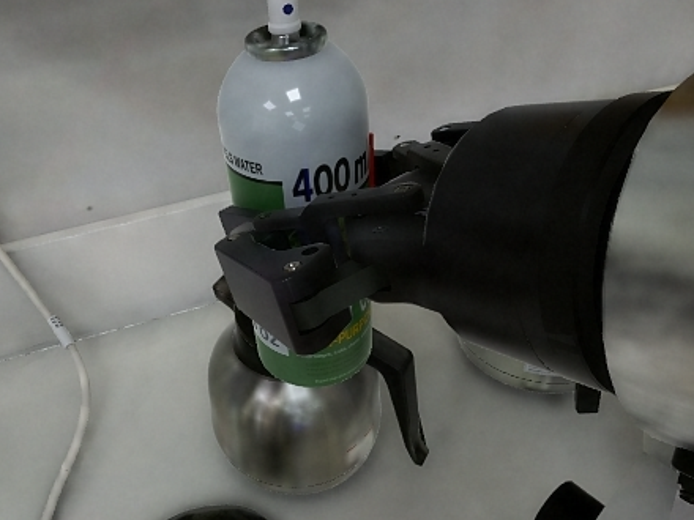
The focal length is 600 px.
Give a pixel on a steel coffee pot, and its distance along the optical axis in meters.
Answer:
[291, 427], 0.497 meters

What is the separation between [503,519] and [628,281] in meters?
0.484

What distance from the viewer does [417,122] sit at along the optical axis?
747 mm

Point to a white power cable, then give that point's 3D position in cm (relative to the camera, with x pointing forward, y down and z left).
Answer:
[26, 286], at (59.8, 2.8, 33.9)

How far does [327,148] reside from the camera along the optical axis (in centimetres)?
23.3

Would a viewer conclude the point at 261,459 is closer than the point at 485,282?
No

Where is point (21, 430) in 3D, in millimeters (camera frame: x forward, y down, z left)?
(605, 182, 345)

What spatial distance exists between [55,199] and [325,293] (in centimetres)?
53.7

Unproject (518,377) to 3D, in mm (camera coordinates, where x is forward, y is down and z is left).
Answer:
(636, 116, -166)

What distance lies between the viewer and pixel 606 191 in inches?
5.43

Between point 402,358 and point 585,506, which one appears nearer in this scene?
point 585,506

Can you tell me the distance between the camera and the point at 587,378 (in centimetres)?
15.2

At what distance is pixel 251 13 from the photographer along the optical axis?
1.929 ft

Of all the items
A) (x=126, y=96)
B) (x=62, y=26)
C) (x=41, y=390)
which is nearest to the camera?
(x=62, y=26)

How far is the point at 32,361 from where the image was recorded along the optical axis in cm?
68.1

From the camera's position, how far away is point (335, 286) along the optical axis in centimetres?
18.0

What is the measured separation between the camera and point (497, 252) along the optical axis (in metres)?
0.151

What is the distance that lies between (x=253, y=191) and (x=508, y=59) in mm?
592

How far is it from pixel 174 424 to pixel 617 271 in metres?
0.570
